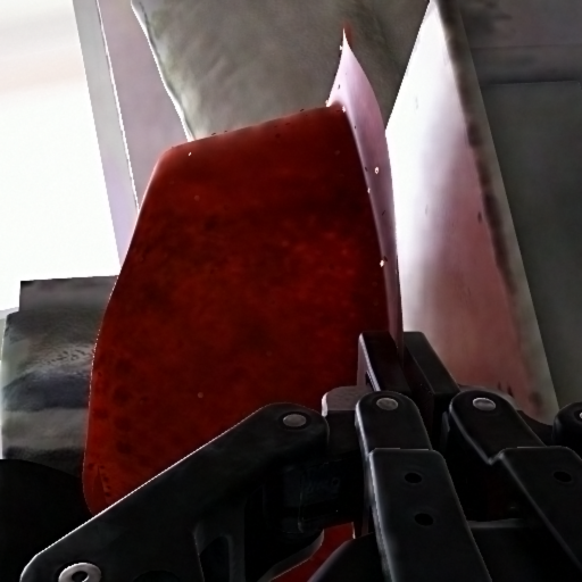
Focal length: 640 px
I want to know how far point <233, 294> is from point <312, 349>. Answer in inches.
1.1 inches

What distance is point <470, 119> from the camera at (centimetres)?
22.1 centimetres

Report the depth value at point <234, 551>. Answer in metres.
0.102 metres

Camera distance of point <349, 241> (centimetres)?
18.2 centimetres

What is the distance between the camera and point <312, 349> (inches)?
7.1 inches

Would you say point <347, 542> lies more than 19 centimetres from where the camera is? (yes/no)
No

